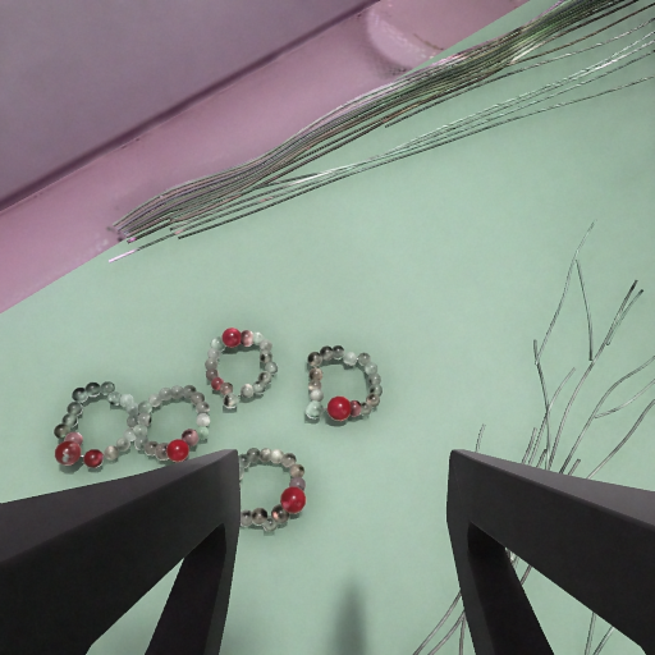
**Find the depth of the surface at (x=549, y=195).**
22.3cm

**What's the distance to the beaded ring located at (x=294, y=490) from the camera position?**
17.0cm

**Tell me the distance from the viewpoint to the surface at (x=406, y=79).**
24.6cm

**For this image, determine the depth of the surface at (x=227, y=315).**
20.4cm

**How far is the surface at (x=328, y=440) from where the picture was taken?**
18.4cm

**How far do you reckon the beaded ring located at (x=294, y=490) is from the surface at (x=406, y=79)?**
18.2cm

